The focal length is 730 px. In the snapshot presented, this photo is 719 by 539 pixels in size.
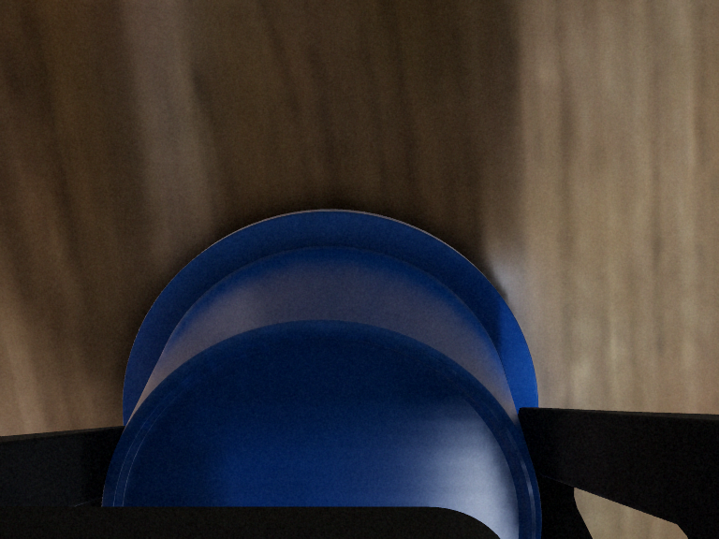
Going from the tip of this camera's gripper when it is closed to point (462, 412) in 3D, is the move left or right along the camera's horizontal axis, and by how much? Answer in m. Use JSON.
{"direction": "right", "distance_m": 0.020}

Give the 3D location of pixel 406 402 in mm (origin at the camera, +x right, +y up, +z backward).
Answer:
(6, -18, -99)

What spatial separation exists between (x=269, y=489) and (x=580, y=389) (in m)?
0.07

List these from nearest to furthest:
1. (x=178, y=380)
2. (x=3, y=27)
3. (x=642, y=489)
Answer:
(x=642, y=489), (x=178, y=380), (x=3, y=27)

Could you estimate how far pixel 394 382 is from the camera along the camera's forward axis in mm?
98

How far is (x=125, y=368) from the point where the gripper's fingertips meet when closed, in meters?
0.05

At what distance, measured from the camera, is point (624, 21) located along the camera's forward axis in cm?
13.4

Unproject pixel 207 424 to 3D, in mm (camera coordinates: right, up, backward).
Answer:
(-21, -21, -99)

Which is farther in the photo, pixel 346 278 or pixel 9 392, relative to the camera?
pixel 9 392

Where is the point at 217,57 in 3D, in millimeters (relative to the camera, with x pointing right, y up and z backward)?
(-26, 39, -135)

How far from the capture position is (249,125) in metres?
0.14

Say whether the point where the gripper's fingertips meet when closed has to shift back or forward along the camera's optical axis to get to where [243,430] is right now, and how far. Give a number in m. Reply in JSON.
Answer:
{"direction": "back", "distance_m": 0.026}

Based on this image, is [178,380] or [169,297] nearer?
[178,380]

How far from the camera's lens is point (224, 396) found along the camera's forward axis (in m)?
0.10

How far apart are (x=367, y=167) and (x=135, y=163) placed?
0.04 m

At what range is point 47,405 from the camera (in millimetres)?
148

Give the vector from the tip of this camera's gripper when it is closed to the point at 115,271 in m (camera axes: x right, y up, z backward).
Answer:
(-0.042, 0.031, -0.017)

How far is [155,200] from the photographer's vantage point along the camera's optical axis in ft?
0.46

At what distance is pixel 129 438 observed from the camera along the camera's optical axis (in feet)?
0.32

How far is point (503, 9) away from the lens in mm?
134

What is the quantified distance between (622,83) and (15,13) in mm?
113

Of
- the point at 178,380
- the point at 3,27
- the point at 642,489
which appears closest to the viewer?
the point at 642,489

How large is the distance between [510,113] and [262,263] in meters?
0.06

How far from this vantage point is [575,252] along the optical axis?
14.3cm

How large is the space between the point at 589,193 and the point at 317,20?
6.1 cm

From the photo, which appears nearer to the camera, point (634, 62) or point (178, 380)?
point (178, 380)

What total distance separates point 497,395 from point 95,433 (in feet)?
0.19
